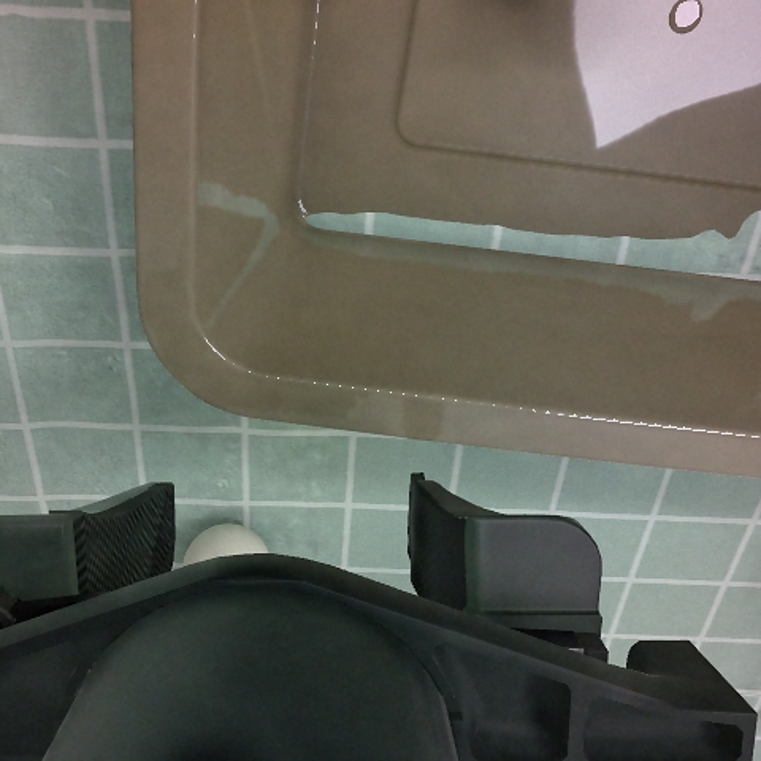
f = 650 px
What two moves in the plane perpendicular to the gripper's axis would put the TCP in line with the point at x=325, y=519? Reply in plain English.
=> Move 0.012 m to the right and 0.050 m down.
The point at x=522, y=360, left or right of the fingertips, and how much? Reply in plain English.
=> Around 0.069 m to the right.
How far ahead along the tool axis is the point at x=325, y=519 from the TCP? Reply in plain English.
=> Around 0.118 m to go.
